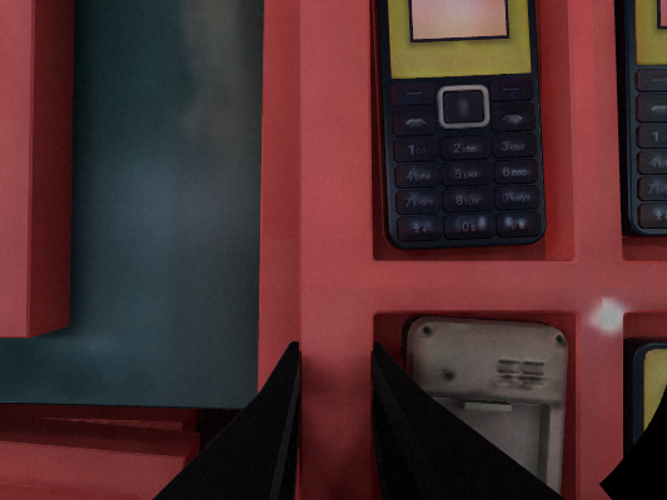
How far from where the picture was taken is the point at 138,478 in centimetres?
18.7

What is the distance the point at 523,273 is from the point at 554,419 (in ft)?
0.148

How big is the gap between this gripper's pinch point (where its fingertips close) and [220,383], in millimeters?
90

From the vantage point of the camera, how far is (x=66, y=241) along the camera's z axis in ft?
0.586

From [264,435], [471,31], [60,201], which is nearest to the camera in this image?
[264,435]

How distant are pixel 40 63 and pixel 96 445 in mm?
186

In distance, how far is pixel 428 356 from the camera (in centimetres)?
11.6

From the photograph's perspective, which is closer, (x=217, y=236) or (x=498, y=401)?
(x=498, y=401)

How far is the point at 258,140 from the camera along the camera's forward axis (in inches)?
7.45

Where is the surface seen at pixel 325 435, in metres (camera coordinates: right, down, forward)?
(-0.002, 0.055, 0.112)

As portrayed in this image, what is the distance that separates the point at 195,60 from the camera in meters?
0.188

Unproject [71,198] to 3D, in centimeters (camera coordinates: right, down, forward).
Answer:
(-13.1, -2.6, 18.3)

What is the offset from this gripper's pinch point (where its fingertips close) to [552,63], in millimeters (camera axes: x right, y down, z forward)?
(71, -96, 5)

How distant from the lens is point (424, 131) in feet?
0.385

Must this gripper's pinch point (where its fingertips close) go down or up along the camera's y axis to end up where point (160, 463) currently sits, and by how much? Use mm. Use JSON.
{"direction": "down", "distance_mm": 73}

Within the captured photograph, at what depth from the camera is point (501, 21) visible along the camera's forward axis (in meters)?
0.119

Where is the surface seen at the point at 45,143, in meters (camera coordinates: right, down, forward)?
(-0.129, -0.048, 0.163)

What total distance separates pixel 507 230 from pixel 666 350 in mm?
60

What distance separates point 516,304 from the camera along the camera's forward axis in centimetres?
11.6

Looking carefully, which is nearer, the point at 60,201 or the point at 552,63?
the point at 552,63

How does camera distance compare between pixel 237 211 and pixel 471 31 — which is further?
pixel 237 211

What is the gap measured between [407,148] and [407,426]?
3.06 inches

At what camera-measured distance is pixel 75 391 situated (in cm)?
18.2

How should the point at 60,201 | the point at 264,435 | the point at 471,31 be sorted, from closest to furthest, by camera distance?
the point at 264,435 → the point at 471,31 → the point at 60,201

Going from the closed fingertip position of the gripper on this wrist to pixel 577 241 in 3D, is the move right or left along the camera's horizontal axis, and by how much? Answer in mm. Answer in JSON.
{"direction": "right", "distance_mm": 73}

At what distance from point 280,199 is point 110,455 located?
0.157 m

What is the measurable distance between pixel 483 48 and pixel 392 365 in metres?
0.099
